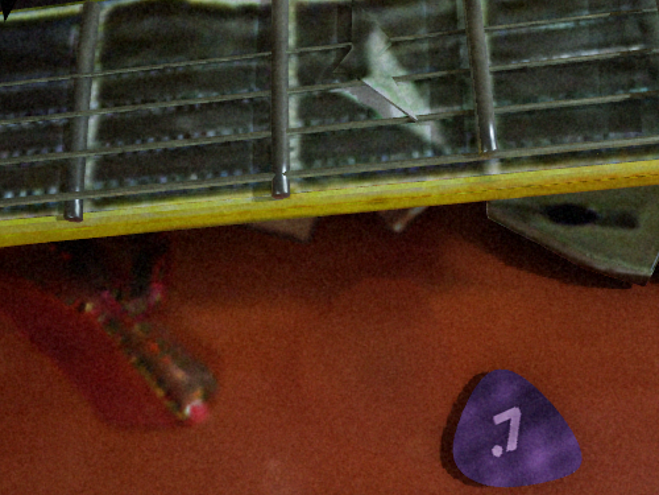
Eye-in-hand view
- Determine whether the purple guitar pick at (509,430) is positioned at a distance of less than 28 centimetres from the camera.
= Yes.
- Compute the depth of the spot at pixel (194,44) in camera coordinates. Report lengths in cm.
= 12.9
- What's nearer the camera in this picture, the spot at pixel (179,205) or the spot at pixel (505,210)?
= spot at pixel (179,205)
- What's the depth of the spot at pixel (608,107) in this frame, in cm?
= 10.8
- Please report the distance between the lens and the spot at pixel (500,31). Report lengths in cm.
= 11.7
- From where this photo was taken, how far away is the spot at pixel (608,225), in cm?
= 14.9
